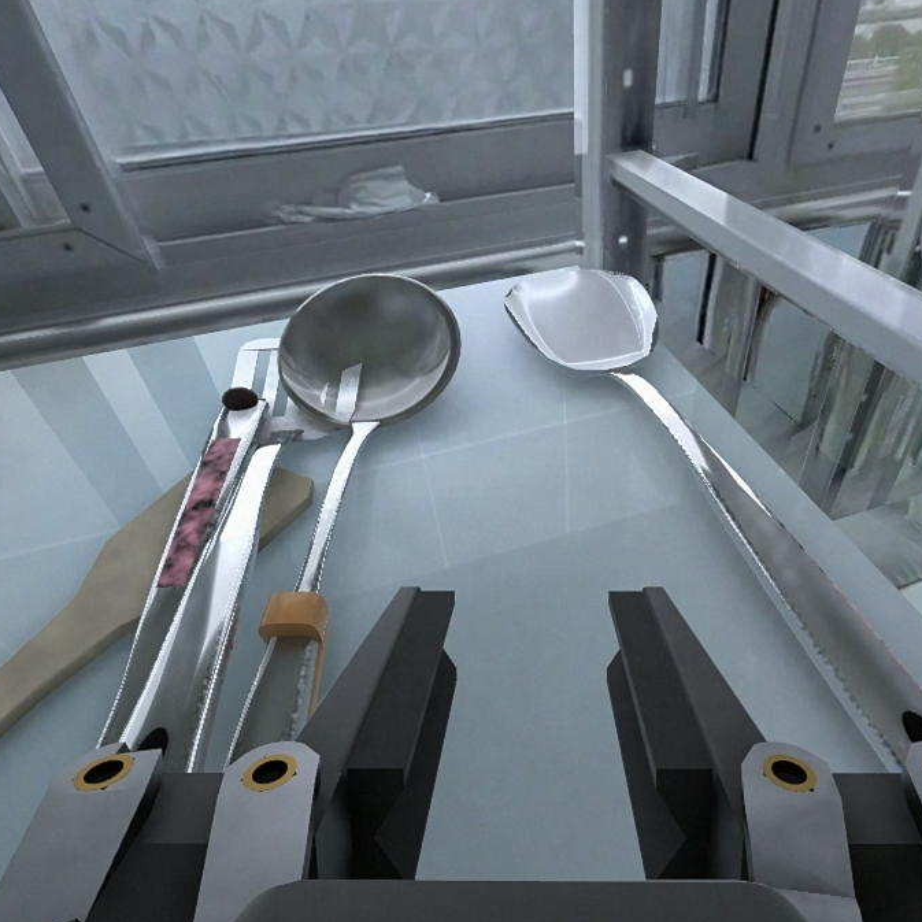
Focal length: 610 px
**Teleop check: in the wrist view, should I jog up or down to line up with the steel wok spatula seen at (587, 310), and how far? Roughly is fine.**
7 centimeters up.

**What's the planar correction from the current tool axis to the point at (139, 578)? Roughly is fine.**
17 centimeters left, 4 centimeters down.

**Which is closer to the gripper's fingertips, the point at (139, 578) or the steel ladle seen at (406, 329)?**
The point at (139, 578).

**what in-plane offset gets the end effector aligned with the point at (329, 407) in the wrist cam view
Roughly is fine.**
12 centimeters left, 2 centimeters up.

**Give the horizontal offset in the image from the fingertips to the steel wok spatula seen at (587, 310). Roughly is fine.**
4 centimeters right.

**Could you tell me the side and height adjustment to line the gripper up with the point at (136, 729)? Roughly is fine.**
11 centimeters left, 4 centimeters down.

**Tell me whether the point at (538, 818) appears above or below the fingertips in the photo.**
Below.

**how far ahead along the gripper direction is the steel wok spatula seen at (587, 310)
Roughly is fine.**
Approx. 30 centimeters.

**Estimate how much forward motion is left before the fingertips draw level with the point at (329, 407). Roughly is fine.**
Approx. 23 centimeters.

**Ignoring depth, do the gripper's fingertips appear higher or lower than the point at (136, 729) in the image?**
Higher.

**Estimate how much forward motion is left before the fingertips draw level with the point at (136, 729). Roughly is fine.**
Approx. 3 centimeters.

